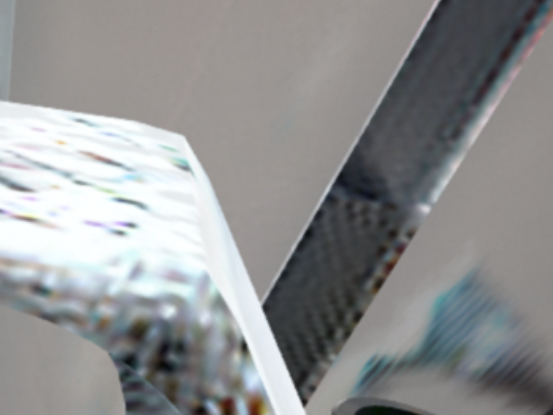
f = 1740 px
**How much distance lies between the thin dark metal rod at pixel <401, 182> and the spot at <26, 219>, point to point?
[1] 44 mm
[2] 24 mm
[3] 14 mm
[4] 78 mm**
4

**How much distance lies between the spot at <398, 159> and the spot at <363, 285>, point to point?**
15 mm

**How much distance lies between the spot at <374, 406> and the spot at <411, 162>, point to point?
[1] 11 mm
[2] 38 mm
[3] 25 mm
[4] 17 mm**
2

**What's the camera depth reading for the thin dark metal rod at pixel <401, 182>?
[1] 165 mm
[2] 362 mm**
1

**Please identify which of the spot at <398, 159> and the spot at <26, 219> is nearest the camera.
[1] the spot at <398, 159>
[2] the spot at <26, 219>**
2

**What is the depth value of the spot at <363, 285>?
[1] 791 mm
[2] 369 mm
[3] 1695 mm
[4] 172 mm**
4

